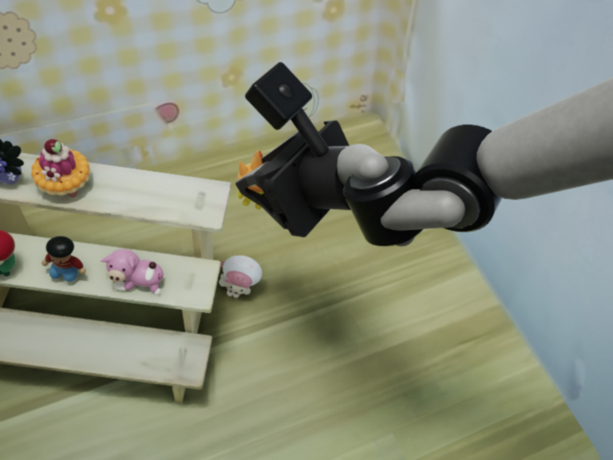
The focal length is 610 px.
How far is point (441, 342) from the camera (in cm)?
77.6
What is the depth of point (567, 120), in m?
0.369
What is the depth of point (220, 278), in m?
0.796
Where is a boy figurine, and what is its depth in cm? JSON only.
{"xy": [66, 266], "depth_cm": 63.6}
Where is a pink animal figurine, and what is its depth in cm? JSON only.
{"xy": [136, 273], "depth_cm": 64.2}
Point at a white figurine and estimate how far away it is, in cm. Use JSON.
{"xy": [235, 268], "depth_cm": 75.6}
